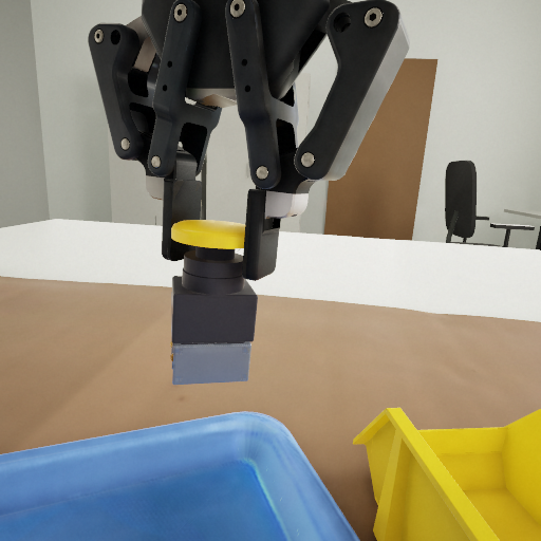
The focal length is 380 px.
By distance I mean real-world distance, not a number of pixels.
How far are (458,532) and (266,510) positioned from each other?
11.3cm

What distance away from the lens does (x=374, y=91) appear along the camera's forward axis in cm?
13.4

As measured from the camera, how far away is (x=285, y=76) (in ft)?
0.49

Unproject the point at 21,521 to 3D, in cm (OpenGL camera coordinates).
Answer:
(-14.0, -14.2, -21.7)

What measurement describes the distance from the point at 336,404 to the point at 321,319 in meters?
0.21

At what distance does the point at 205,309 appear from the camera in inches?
6.59

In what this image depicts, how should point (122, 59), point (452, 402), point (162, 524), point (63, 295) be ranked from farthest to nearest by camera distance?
point (63, 295), point (452, 402), point (162, 524), point (122, 59)

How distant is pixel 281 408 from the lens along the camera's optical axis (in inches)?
13.42

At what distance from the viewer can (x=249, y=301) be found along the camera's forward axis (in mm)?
172

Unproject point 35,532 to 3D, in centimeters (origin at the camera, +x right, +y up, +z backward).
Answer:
(-12.9, -14.4, -21.1)

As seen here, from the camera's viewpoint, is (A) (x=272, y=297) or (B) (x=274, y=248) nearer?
(B) (x=274, y=248)

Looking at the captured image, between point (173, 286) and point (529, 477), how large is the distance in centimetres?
24.9

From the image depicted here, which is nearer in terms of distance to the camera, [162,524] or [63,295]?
[162,524]

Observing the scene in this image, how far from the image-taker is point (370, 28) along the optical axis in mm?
122

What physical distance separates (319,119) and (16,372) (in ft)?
1.28

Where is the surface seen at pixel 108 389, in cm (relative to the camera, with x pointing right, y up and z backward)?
(-15.0, -11.0, -35.6)

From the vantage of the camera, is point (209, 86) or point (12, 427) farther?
point (12, 427)

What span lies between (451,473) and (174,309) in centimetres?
22.2

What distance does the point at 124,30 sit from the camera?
16.4cm

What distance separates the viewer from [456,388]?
390 mm

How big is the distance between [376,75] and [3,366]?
429 mm

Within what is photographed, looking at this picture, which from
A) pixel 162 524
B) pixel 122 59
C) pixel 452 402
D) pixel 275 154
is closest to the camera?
pixel 275 154

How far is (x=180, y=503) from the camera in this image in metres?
0.23
